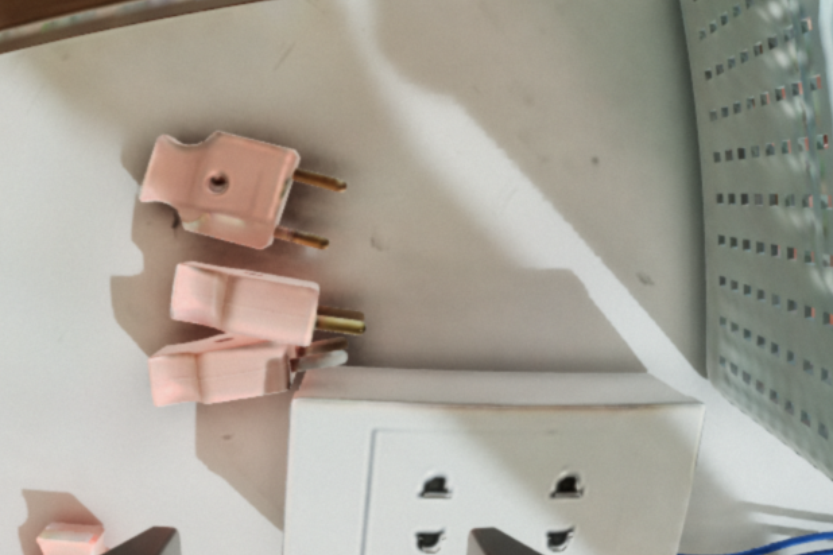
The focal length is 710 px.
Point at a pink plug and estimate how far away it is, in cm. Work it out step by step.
Pixel: (254, 294)
Edges: (172, 290), (365, 324)
Size in the image = √((365 − 172)² + (324 − 290)²) = 196 px
Real size ≈ 5.6 cm
Depth = focal length × real size / size in the image = 710 × 5.6 / 196 = 20.3 cm
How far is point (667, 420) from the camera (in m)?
0.182
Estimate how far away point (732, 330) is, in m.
0.199
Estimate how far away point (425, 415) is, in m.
0.184
